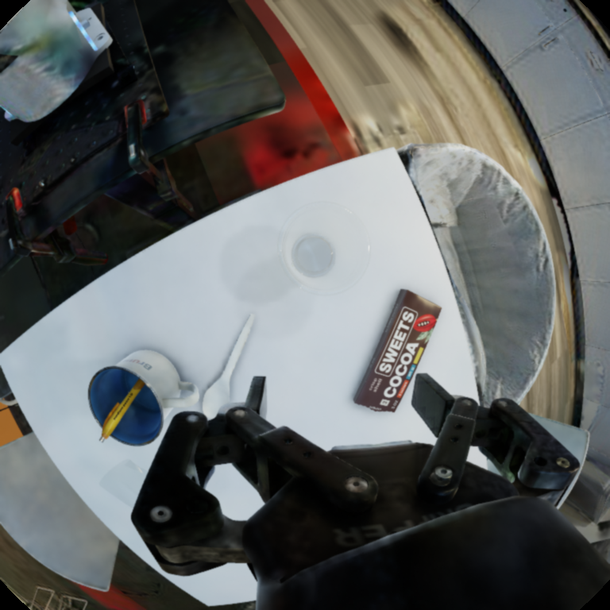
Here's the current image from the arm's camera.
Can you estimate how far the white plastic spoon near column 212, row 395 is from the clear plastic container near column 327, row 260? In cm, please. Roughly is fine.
about 23 cm

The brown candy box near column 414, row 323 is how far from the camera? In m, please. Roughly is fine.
about 0.35 m

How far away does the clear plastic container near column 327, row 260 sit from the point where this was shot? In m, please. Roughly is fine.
about 0.34 m

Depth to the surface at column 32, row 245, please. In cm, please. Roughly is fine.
about 24 cm

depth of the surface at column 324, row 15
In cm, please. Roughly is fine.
about 93 cm

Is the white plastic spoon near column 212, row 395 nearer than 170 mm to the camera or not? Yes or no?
no

